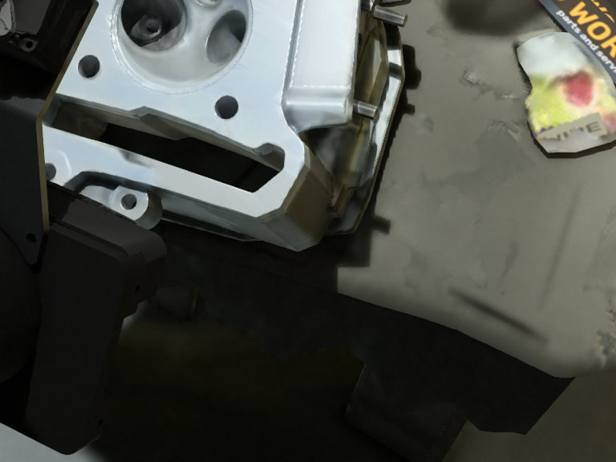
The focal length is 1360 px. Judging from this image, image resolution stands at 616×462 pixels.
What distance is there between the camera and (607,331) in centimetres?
55.4

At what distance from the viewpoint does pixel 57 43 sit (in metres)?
0.381

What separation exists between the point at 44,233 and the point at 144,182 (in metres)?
0.107

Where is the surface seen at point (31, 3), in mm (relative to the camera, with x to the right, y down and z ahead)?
(-76, -62, 371)

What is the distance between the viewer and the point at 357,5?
498mm

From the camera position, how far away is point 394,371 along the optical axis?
64.9 cm

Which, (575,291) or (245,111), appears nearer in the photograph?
(245,111)

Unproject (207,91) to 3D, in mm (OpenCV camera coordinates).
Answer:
(-37, -51, 498)

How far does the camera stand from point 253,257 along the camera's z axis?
571 mm

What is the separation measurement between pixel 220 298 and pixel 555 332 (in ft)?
0.546

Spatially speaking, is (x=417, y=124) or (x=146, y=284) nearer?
(x=146, y=284)

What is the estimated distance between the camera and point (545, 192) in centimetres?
56.9

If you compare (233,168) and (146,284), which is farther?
(233,168)

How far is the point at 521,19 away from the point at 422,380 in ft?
0.565

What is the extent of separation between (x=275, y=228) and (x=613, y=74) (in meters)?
0.184

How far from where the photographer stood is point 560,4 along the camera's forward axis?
24.20 inches

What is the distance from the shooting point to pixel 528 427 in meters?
0.654
